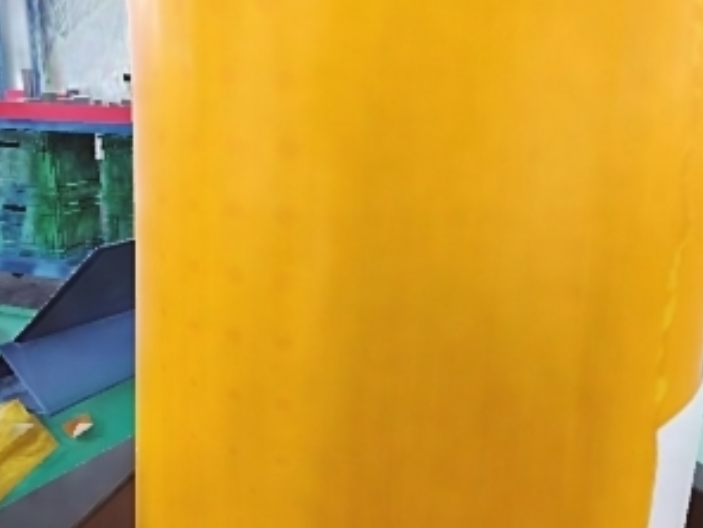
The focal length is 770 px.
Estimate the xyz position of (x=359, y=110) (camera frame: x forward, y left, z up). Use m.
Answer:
(0.052, -0.001, 0.010)

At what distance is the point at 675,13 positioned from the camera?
5.4 centimetres

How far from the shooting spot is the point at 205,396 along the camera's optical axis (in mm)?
60

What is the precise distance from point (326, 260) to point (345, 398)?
1.0 centimetres

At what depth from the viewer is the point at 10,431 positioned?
0.492 meters

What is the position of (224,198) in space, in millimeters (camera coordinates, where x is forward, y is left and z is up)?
(56, 9, 5)

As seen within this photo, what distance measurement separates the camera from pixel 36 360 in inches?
22.19

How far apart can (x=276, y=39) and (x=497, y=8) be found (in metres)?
0.015

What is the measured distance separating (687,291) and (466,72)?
0.99 inches

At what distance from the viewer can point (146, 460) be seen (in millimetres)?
69

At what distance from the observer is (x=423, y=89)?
0.170 feet

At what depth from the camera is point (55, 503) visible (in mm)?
77

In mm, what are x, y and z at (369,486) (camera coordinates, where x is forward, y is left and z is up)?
(58, -1, -17)

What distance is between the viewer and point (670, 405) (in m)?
0.063

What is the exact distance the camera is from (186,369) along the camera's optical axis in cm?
6.1

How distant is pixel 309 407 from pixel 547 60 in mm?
29
